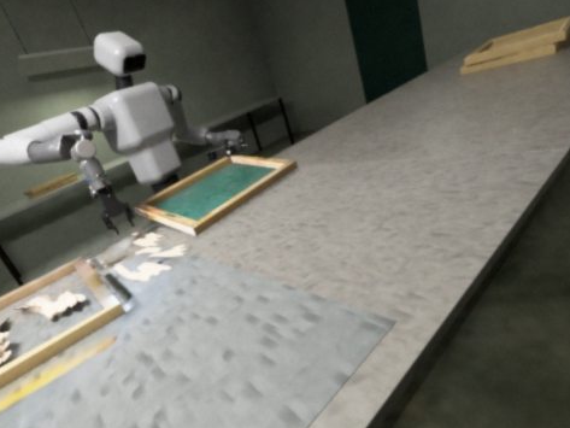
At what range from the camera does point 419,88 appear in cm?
208.6

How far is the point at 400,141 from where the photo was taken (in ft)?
4.116

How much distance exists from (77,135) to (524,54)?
2.003m

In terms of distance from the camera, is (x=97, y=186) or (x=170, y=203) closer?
(x=97, y=186)

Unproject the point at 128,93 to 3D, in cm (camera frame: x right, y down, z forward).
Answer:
(-60.3, -46.2, 132.0)

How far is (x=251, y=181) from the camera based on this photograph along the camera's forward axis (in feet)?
4.288

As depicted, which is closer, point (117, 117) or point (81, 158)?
point (81, 158)

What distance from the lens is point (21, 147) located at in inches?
39.13

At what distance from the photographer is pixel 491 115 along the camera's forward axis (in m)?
1.211

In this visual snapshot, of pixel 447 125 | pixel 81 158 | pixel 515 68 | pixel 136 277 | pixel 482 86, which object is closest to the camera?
pixel 136 277

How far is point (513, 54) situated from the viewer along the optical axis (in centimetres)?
186.8

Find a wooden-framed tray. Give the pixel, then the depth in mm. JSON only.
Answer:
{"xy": [222, 185], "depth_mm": 1338}

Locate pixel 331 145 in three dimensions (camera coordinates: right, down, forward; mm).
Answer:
(191, -287, 1521)

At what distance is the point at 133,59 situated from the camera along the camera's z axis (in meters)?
1.309

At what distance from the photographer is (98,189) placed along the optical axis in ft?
3.338

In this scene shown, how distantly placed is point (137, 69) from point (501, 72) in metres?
1.619

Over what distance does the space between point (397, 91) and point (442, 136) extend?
1.238m

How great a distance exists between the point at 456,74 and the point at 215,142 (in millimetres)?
1422
